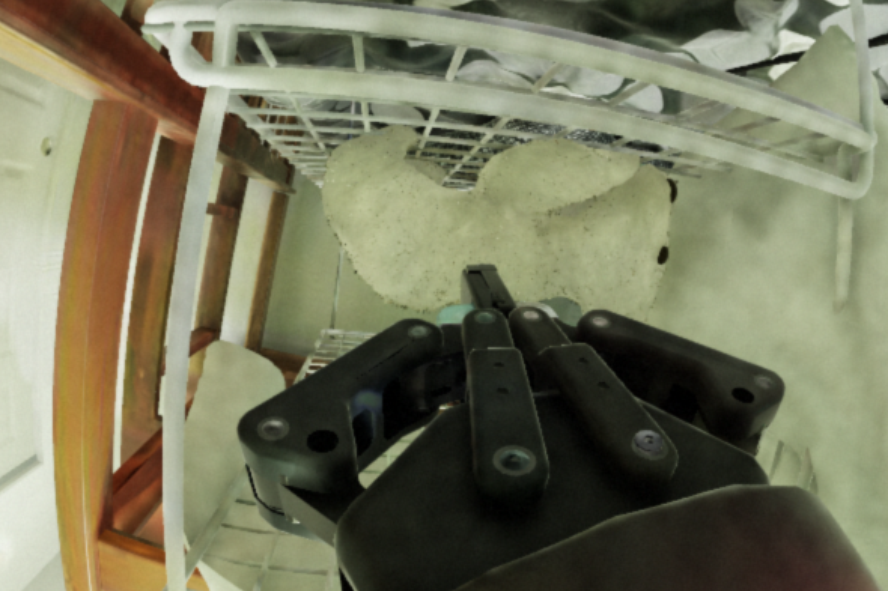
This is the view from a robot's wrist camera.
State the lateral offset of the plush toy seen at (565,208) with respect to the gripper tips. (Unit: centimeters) right: 6.3cm
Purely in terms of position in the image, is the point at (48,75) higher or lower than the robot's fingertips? higher
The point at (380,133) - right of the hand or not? no
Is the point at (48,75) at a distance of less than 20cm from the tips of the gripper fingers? no
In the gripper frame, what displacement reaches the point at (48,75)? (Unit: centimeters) left: 29.8cm, up: 9.6cm, forward: 18.1cm
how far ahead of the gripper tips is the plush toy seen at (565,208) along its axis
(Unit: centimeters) around 8.1cm
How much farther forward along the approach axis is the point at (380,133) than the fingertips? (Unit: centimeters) around 6.7cm
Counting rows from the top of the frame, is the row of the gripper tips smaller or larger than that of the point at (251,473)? smaller
